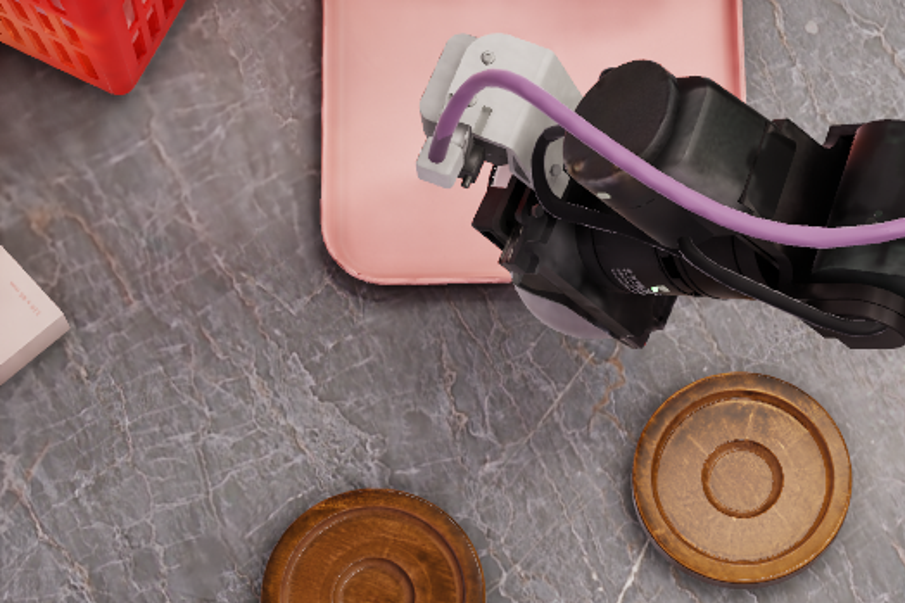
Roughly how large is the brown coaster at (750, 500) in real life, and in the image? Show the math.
Physical span ~ 11.0 cm
Edges: (632, 480), (852, 480)
Span in pixels = 852 - 632 = 220 px
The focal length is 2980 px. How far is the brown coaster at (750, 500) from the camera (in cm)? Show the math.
Distance = focal length * physical span / span in pixels = 2980 * 11.0 / 220 = 149.0 cm
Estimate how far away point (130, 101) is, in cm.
155.8
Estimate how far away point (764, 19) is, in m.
1.58
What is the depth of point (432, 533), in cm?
147.6
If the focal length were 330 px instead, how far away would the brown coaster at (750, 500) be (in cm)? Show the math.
Distance = focal length * physical span / span in pixels = 330 * 11.0 / 220 = 16.5 cm
